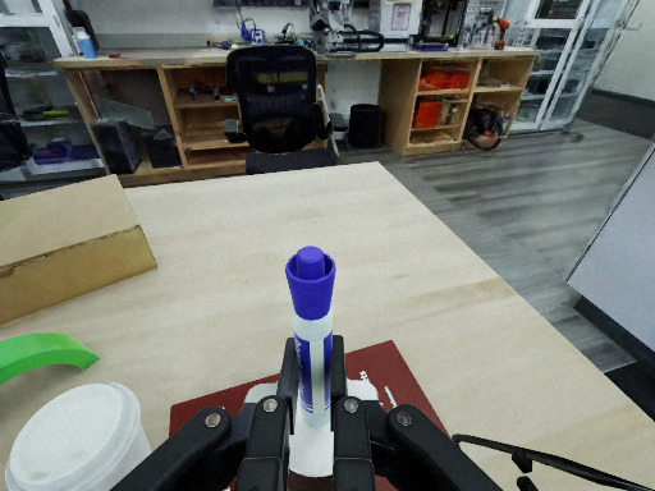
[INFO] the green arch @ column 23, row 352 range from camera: 12.4 in
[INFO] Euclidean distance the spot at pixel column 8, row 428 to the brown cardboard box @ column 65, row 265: 7.7 in
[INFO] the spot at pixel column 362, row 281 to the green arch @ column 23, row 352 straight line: 16.1 in
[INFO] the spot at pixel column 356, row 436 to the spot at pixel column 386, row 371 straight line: 9.8 in
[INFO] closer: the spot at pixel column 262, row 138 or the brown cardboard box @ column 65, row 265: the brown cardboard box @ column 65, row 265
